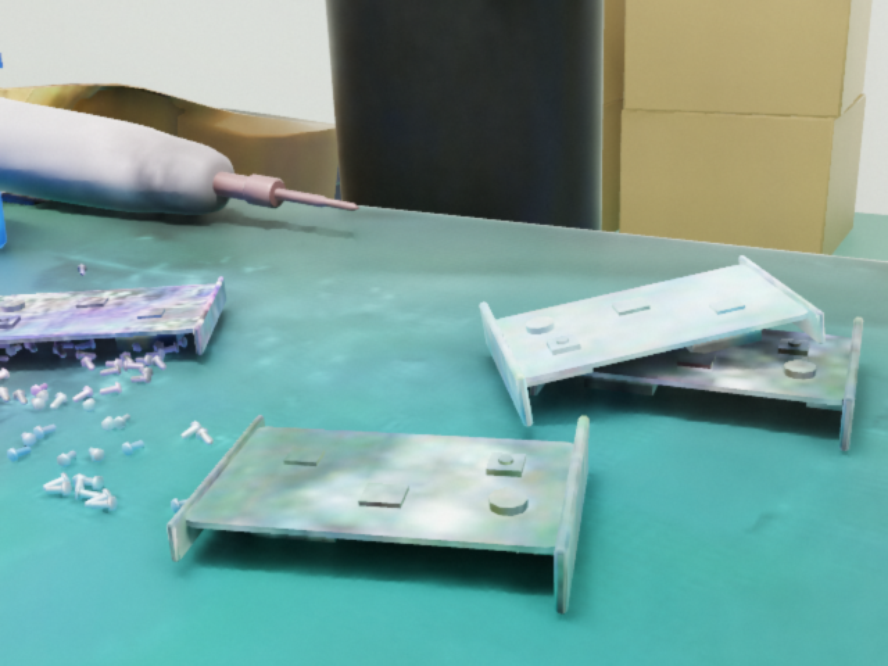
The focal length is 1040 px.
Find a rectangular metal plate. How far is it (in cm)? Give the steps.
Pixel: (625, 319)
Edge pixels: (496, 365), (816, 308)
Span in pixels = sqrt((816 - 496)**2 + (365 - 308)**2) = 325 px
Actual span ~ 6.6 cm
Depth = focal length * actual span / span in pixels = 1040 * 6.6 / 325 = 21.1 cm
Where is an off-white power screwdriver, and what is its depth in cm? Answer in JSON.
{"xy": [140, 163], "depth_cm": 37.3}
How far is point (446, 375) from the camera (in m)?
0.237
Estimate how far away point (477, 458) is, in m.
0.181
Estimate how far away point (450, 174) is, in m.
0.453
